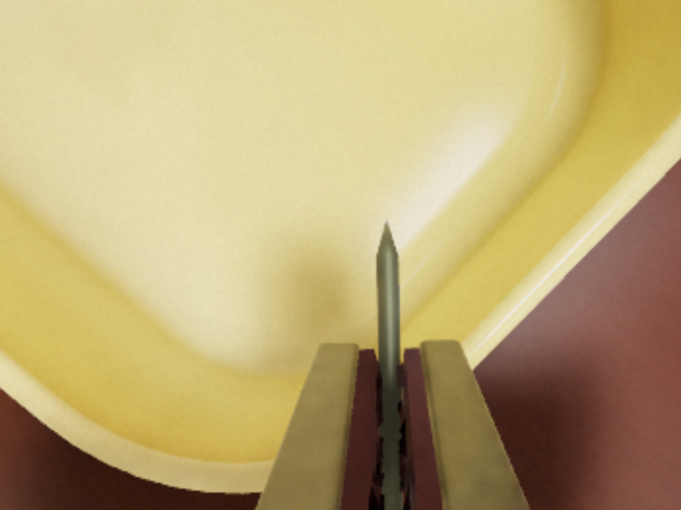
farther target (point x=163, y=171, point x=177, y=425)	point x=163, y=171
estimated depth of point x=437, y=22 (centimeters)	15.6
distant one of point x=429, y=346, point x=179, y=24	point x=179, y=24
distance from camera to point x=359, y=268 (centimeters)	15.8
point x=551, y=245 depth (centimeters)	9.8
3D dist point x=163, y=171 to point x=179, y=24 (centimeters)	3.8
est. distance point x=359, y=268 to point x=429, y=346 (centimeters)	9.0
